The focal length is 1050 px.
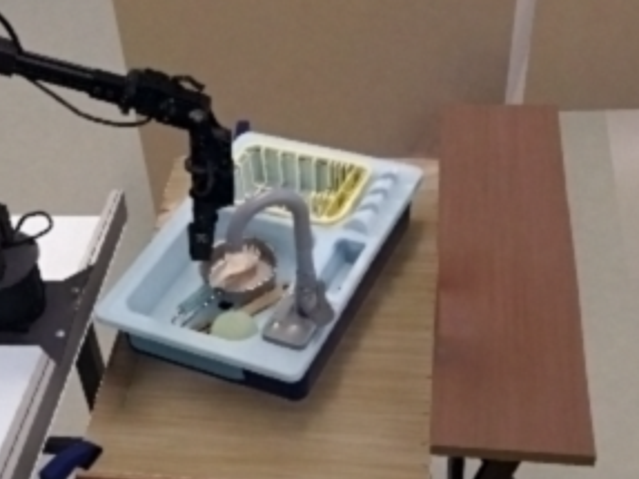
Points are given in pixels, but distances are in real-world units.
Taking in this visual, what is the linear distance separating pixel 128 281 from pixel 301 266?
23.9 cm

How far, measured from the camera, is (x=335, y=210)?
4.425 feet

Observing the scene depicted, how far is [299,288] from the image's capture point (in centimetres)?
114.3

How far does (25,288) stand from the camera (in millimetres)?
1242

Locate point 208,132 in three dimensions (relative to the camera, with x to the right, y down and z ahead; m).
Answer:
(-0.118, -0.114, 1.116)

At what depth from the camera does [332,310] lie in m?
1.132

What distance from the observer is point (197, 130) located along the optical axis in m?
1.114

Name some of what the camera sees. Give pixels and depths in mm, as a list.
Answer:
- yellow basket (335,210): 1349 mm
- blue toy sink (279,350): 1138 mm
- pasta fork (232,264): 1316 mm

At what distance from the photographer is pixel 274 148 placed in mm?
1422

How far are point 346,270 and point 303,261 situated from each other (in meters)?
0.177

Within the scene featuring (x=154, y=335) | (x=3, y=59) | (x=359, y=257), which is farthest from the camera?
(x=359, y=257)

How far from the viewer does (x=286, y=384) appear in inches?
45.66

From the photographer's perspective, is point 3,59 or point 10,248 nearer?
point 3,59

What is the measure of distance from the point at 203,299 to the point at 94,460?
0.230m

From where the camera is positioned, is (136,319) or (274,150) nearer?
(136,319)

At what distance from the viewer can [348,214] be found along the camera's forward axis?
1311 millimetres

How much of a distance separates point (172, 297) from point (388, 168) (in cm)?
31.8

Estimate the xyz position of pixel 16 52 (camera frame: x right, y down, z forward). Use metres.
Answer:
(-0.310, -0.193, 1.061)
